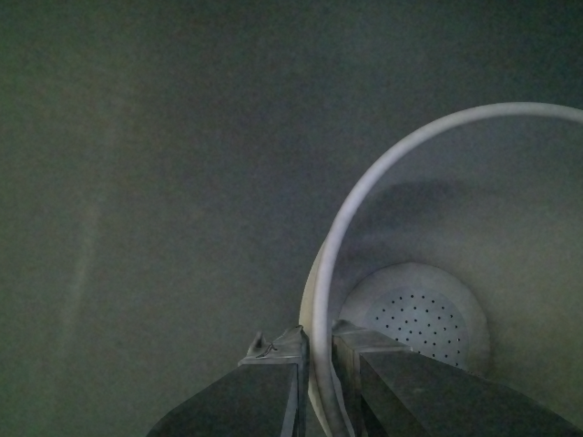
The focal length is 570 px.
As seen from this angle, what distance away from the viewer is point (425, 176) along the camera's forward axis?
0.619 feet

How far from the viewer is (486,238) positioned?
0.769ft

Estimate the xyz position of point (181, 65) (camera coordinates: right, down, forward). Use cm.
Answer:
(-5.9, -8.2, 30.7)

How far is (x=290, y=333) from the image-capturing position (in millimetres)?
142

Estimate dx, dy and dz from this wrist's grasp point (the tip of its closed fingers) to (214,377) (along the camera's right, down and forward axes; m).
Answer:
(-0.044, 0.048, 0.130)

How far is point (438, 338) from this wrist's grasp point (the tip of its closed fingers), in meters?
0.114

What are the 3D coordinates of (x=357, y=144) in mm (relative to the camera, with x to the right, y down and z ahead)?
(36, -40, 308)

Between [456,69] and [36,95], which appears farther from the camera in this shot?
[456,69]

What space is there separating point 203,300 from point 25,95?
0.141 m

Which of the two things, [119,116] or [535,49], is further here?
[535,49]

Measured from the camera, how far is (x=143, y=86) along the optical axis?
302 mm

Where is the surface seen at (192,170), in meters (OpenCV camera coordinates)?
(-0.051, -0.025, 0.297)

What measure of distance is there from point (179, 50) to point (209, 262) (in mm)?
116

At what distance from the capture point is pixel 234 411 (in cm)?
9.0

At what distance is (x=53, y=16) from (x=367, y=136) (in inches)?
7.05

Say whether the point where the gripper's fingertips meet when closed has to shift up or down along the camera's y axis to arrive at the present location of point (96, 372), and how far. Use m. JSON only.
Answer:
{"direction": "down", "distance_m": 0.044}

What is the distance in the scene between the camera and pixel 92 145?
29.4 cm

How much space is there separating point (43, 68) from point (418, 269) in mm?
216

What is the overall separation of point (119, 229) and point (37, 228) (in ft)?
0.130

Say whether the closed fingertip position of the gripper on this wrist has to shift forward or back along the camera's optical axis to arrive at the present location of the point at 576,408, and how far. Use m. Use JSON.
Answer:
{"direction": "forward", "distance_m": 0.058}

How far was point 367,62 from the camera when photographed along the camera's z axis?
1.043 ft

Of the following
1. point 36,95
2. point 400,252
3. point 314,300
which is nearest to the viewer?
point 314,300

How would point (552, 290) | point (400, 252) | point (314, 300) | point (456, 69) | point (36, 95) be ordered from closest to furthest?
1. point (314, 300)
2. point (552, 290)
3. point (400, 252)
4. point (36, 95)
5. point (456, 69)

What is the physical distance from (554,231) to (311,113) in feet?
0.475

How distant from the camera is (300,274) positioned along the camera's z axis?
0.959 feet

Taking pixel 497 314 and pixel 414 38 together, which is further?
pixel 414 38

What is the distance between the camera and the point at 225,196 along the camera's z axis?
0.296 metres
